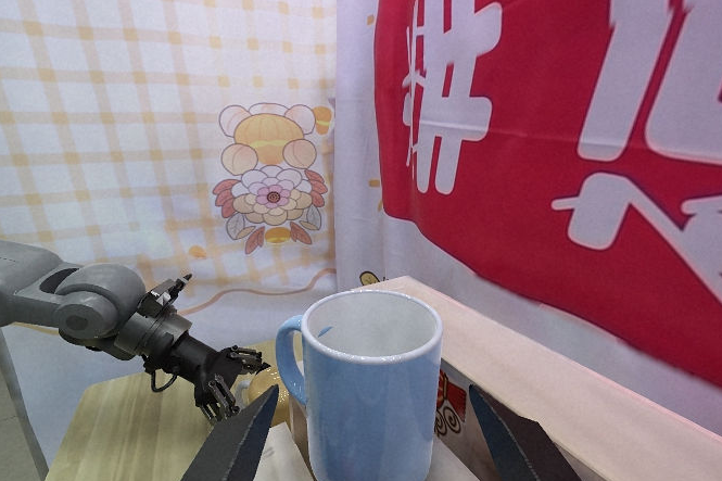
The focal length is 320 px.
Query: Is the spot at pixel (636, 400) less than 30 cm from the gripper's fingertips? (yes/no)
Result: yes
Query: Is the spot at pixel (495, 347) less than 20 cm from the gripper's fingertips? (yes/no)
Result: yes
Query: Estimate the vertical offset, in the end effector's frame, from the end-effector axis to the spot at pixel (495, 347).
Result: down by 1.4 cm
